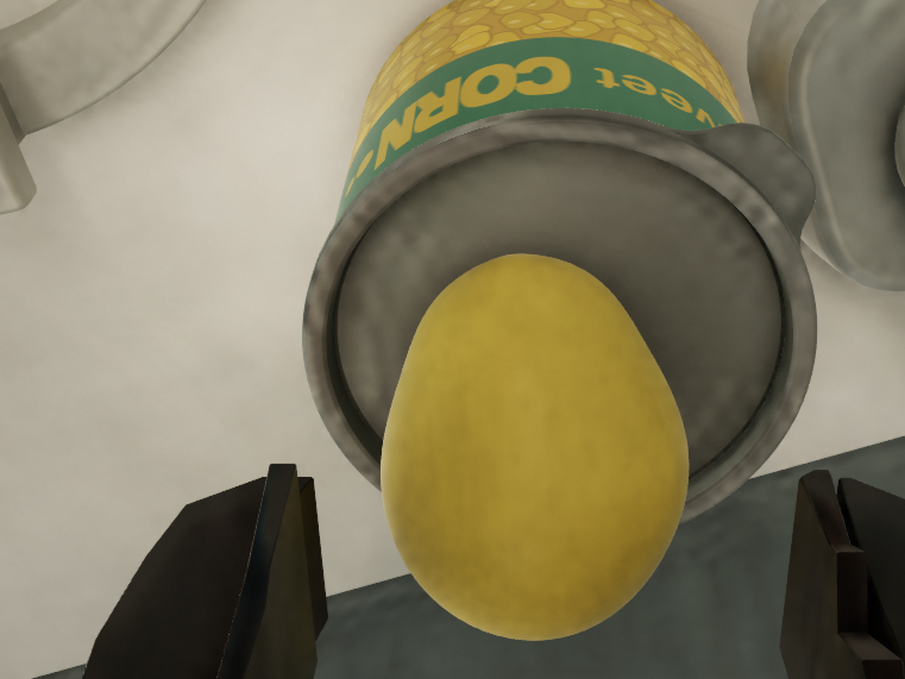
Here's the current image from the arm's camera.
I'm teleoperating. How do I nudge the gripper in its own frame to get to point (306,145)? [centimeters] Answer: 3.9 cm to the left, 0.9 cm up and 8.9 cm forward, relative to the hand.
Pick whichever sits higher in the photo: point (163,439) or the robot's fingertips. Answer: Point (163,439) is higher in the photo.
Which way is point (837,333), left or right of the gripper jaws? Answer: For point (837,333), it's right.
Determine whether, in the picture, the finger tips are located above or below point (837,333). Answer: The finger tips appear below point (837,333) in the picture.
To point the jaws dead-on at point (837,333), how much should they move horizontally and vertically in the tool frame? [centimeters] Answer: To line the gripper up with point (837,333) in its own frame, it should move 5.1 cm to the right and 2.8 cm down.
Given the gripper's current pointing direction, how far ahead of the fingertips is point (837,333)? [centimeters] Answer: 9.0 cm along the approach axis.
